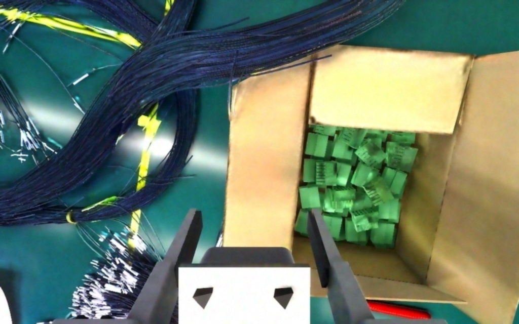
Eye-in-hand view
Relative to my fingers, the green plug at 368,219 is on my right.
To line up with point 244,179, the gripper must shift left.
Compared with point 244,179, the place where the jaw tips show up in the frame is lower.
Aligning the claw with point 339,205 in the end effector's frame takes 9.1 centimetres right and 6.4 centimetres down.
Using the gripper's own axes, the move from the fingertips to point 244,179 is 1.1 centimetres left, 1.7 centimetres down and 8.3 centimetres forward.
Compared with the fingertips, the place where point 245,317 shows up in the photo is lower.
